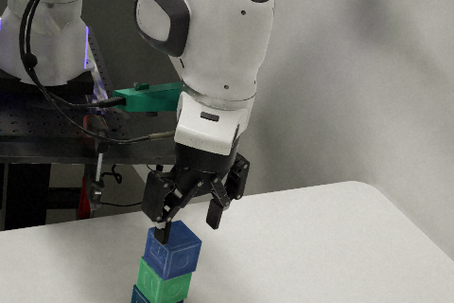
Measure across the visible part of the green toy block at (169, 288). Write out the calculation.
Actual size ≈ 7.4 cm
Endpoints: (137, 278), (187, 294)
Size in pixels = √((187 - 137)² + (294 - 278)²) = 52 px
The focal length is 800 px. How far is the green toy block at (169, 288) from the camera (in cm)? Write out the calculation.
Distance = focal length · actual size / size in pixels = 800 · 7.4 / 52 = 113.8 cm
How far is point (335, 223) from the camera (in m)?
1.473
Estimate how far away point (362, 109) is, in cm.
162.5
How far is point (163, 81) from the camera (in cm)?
157.0
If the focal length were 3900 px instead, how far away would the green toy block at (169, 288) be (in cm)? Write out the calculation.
Distance = focal length · actual size / size in pixels = 3900 · 7.4 / 52 = 555.0 cm
